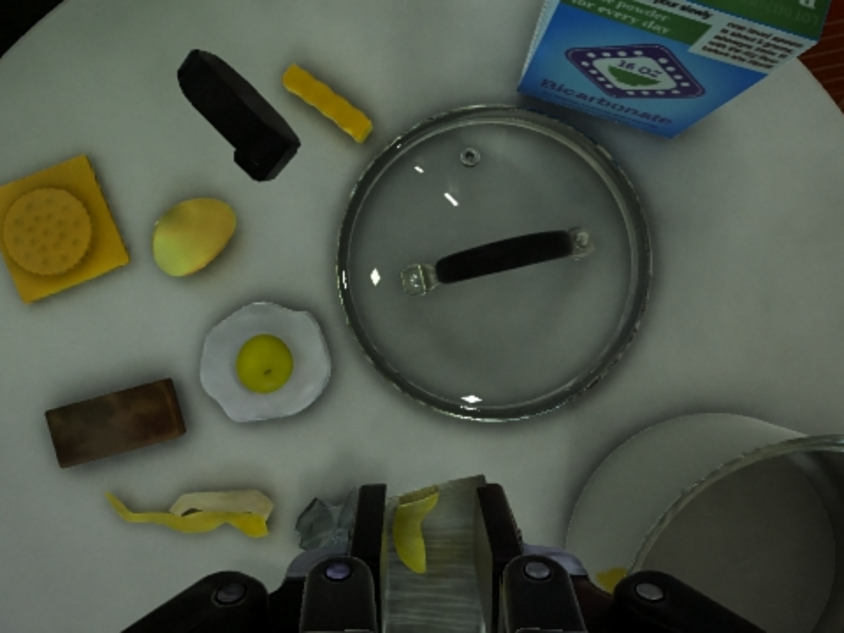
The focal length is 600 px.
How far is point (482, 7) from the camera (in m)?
0.329
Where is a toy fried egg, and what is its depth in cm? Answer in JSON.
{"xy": [280, 377], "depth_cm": 31.9}
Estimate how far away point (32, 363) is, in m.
0.330
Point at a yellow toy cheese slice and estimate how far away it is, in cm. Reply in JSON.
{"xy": [60, 176], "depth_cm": 32.4}
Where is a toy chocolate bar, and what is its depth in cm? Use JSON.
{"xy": [132, 412], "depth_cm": 32.0}
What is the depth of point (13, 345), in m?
0.329
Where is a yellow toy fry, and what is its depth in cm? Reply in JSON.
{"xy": [333, 102], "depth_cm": 31.7}
